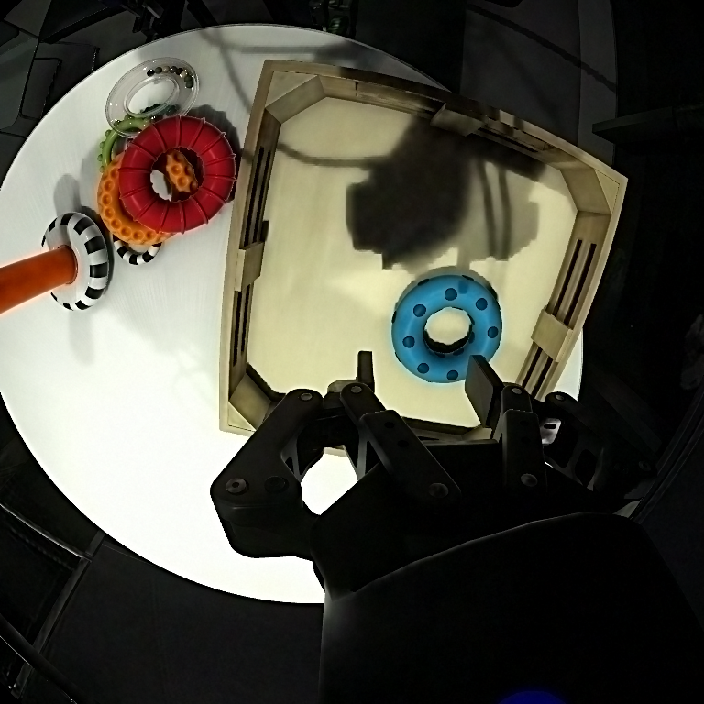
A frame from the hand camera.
* **the red ring located at column 135, row 165 depth (from camera):** 171 millimetres.
* **the clear ring located at column 175, row 104 depth from viewpoint:** 180 millimetres.
* **closest between the orange post located at column 84, row 263 and point column 368, row 106:** Point column 368, row 106.
* **point column 544, row 131 depth from viewpoint:** 167 millimetres.
* **point column 272, row 13 depth estimate:** 346 millimetres.
* **depth gap point column 173, row 493 vs point column 379, row 529:** 339 millimetres.
